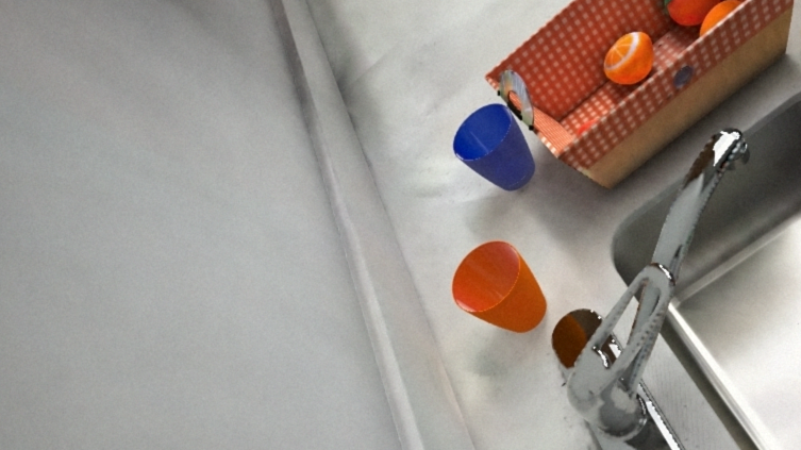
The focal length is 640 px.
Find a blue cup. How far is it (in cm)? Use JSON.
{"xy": [500, 154], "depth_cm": 68.7}
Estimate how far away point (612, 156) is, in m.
0.629
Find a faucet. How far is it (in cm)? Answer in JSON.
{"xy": [637, 445], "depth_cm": 51.7}
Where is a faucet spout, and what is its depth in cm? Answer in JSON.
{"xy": [703, 172], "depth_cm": 44.3}
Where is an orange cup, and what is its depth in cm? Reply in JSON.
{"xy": [499, 294], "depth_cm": 66.8}
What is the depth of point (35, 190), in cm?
37.1
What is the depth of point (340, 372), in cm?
53.8
